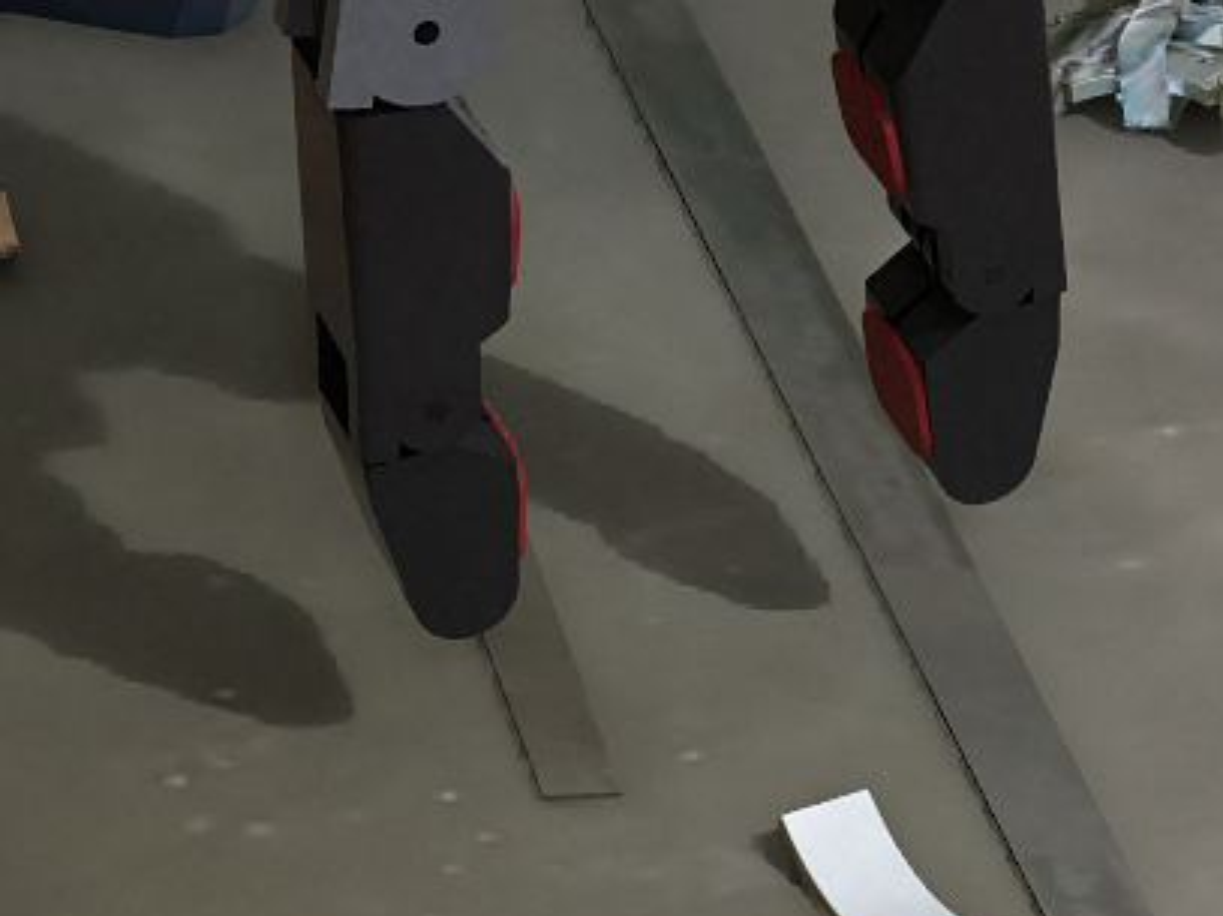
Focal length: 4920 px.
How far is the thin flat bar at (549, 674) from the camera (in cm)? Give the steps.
Real size ≈ 2.0 cm
Opposite edges: (502, 692), (576, 664)
Size in the image = √((576 − 502)² + (692 − 664)²) = 79 px
Depth = focal length × real size ÷ size in the image = 4920 × 2.0 ÷ 79 = 124.6 cm
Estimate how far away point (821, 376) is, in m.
1.31
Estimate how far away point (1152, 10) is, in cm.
142.4
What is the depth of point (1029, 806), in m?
1.16
